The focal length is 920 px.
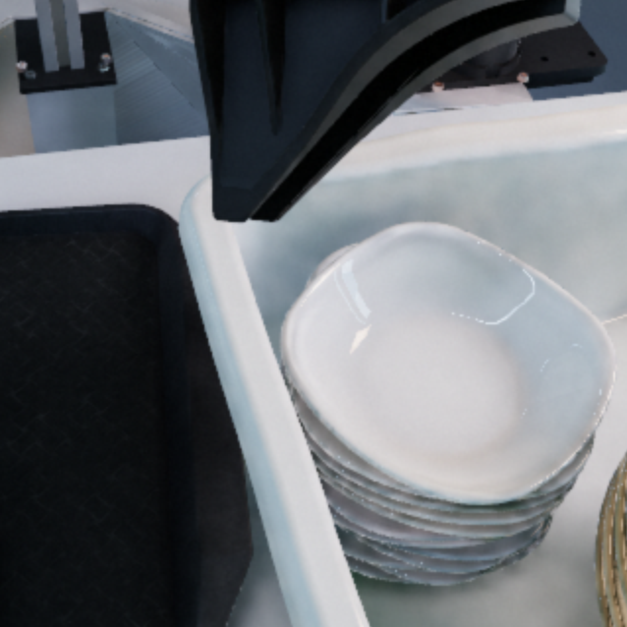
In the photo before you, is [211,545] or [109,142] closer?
[211,545]

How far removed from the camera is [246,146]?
0.936ft

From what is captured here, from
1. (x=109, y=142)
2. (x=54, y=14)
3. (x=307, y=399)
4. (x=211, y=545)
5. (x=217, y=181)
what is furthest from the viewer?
(x=109, y=142)

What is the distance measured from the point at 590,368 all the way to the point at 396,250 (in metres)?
0.10

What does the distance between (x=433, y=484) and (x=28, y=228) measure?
324mm

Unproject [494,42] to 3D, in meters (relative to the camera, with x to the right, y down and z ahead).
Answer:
(0.056, -0.084, 0.284)

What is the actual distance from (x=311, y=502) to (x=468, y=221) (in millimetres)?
201

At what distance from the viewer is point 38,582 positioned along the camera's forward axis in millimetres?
436

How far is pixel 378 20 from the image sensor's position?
25.8 cm

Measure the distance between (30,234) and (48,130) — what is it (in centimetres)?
28.3

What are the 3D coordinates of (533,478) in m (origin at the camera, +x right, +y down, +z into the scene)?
(0.081, 0.060, 0.355)

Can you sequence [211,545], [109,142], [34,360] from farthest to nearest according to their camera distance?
[109,142]
[34,360]
[211,545]

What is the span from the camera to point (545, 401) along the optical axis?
399mm

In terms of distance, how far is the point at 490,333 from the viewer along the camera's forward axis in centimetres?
42.6

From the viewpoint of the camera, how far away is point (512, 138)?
1.435 feet

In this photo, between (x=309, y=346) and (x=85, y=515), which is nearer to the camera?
(x=309, y=346)

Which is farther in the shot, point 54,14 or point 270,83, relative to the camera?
point 54,14

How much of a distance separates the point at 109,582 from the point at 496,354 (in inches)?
8.20

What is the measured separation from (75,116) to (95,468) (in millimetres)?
431

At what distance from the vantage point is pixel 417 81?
28.8 centimetres

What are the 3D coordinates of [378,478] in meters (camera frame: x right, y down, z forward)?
(0.024, 0.062, 0.357)

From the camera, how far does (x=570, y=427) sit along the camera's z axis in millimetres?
378

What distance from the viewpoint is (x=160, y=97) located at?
2.501 ft
